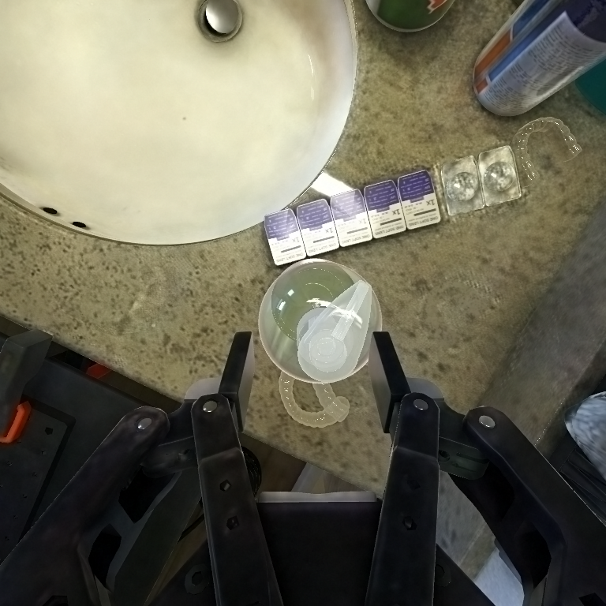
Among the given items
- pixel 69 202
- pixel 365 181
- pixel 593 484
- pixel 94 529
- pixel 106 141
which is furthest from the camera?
pixel 106 141

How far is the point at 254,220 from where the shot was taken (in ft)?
1.16

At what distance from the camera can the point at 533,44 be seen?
212 millimetres

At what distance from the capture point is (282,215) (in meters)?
0.29

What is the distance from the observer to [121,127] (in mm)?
411

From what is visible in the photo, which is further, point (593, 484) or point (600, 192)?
point (600, 192)

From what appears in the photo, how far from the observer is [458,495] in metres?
0.28

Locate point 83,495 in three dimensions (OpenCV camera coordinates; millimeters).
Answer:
(-54, 47, 83)

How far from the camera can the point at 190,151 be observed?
0.42 m

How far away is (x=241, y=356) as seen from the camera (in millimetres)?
131

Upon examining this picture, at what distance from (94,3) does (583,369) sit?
61.9 centimetres

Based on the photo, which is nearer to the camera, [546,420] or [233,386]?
[233,386]

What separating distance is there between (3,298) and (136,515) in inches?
12.22

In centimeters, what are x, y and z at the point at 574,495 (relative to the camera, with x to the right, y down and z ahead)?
(6.7, 4.7, 8.2)

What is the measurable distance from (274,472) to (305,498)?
4.133 ft

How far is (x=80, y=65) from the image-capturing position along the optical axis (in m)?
0.40

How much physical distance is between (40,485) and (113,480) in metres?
0.34
